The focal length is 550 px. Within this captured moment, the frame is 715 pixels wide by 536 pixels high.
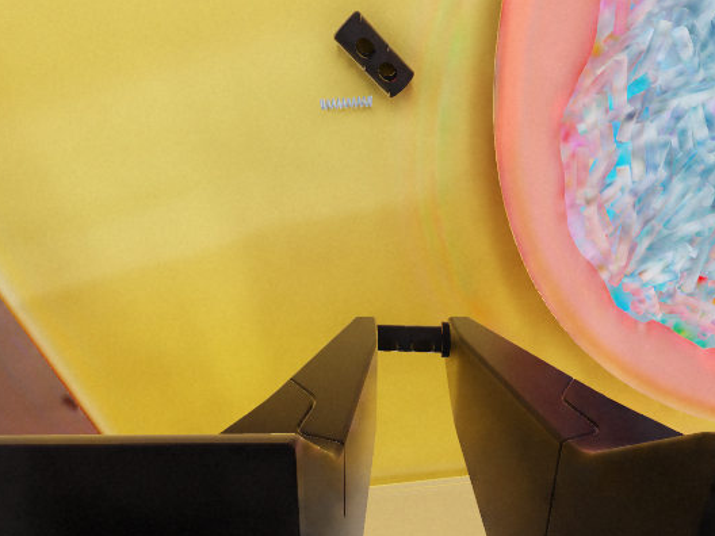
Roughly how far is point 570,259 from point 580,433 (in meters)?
0.07

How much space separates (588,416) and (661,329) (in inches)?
3.69

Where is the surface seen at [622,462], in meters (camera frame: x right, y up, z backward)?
(0.024, -0.017, -0.049)

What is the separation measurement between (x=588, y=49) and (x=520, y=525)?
9.5 centimetres

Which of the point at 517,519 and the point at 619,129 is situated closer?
the point at 517,519

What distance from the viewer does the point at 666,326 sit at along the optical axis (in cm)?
14.4

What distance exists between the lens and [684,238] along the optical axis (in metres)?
0.13

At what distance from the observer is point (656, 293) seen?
0.440 ft

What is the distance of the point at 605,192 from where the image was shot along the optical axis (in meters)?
0.12

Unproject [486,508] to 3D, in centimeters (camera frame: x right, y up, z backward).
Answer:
(2.0, -3.8, -8.6)

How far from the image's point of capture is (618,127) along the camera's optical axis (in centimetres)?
11.5

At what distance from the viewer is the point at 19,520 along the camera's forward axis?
0.04 m

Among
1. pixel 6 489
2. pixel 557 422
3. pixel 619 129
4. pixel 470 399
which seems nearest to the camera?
pixel 6 489

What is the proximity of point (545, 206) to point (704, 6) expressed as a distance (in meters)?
0.05

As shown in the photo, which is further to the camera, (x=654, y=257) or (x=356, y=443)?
(x=654, y=257)

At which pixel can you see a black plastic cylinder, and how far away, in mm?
[442, 336], 106 mm

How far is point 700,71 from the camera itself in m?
0.11

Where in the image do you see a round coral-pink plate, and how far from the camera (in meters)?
[543, 85], 0.111 meters

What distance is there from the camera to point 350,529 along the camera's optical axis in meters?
0.07
